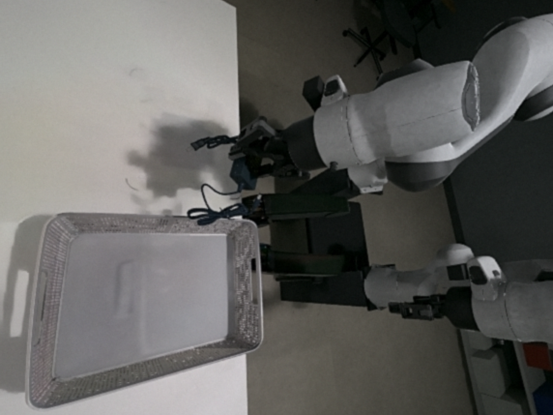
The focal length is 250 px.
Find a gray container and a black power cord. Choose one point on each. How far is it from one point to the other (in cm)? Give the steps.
Gray container: pixel (154, 314), depth: about 53.4 cm
Black power cord: pixel (249, 163), depth: about 41.5 cm
Offset across the image: about 38.4 cm
Depth offset = 53.4 - 41.5 = 11.9 cm
Distance = sqrt(offset across the image^2 + depth offset^2) = sqrt(38.4^2 + 11.9^2) = 40.2 cm
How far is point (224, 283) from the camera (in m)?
0.63
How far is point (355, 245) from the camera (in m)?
1.37
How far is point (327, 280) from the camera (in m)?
1.17
